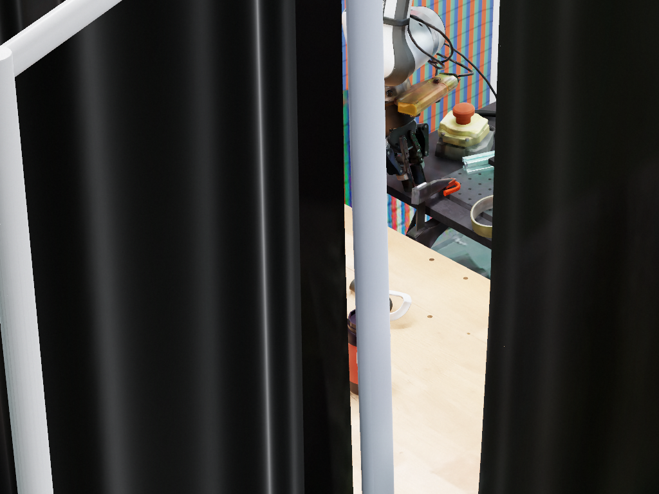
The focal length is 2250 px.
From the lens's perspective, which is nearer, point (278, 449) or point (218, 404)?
point (218, 404)

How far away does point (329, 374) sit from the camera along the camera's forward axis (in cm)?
284.3

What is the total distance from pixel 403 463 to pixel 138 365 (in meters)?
1.25

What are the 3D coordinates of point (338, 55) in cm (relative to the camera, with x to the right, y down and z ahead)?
(1.0, -22.7, 267.3)

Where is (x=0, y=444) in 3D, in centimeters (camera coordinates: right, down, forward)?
(-48.6, 29.2, 332.8)

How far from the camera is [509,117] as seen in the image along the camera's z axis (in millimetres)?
2557

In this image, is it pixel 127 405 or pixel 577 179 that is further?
pixel 577 179

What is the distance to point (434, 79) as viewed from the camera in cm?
395.6

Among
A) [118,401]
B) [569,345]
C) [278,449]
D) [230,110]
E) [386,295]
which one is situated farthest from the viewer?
[569,345]

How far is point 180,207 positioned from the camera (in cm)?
216.4

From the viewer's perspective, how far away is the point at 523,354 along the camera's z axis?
9.188 ft

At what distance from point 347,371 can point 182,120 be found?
771mm

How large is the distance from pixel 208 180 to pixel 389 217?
282.7 centimetres

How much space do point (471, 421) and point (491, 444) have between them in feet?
2.10

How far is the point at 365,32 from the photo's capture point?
2.29m

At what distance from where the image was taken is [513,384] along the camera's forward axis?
9.200 ft

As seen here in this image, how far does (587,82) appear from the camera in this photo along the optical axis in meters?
2.72
